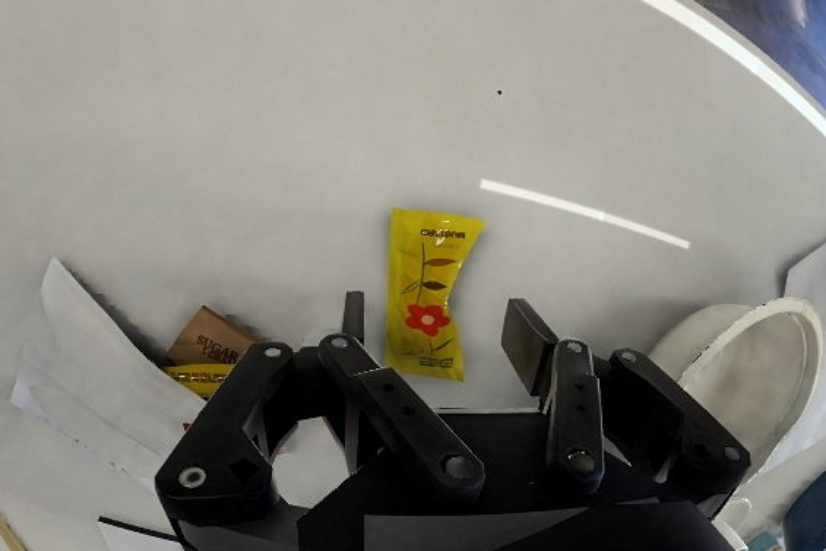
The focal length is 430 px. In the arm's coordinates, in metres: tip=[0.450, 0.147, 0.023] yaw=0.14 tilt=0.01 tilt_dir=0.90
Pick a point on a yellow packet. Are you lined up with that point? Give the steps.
Yellow packet: pixel (433, 344)
Spot straight below the gripper: (431, 303)
Error right in the image ~ 0.002 m
Error up in the image ~ -0.019 m
Image right, in the arm's axes = (cos(yaw), sin(yaw)) = (cos(0.14), sin(0.14)) = (0.990, 0.140)
Image up, in the arm's axes = (-sin(yaw), cos(yaw)) = (-0.140, 0.990)
Move = error right * image right + error up * image up = 0.002 * (0.990, 0.140) + (-0.019) * (-0.140, 0.990) = (0.005, -0.019) m
New position = tip + move = (0.450, 0.147) + (0.005, -0.019) = (0.455, 0.128) m
Distance to move = sqrt(0.005**2 + (-0.019)**2) = 0.01965 m
Lined up (within 0.02 m)? 0.01965 < 0.02, so yes
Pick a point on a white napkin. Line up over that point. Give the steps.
White napkin: pixel (78, 317)
Spot straight below the gripper: (431, 303)
Error right in the image ~ -0.168 m
Error up in the image ~ -0.013 m
Image right, in the arm's axes = (cos(yaw), sin(yaw)) = (cos(0.14), sin(0.14)) = (0.990, 0.140)
Image up, in the arm's axes = (-sin(yaw), cos(yaw)) = (-0.140, 0.990)
Move = error right * image right + error up * image up = -0.168 * (0.990, 0.140) + (-0.013) * (-0.140, 0.990) = (-0.165, -0.036) m
New position = tip + move = (0.450, 0.147) + (-0.165, -0.036) = (0.285, 0.111) m
Distance to move = sqrt((-0.165)**2 + (-0.036)**2) = 0.169 m
Lined up to begin with (within 0.02 m)? 0.169 >= 0.02, so no
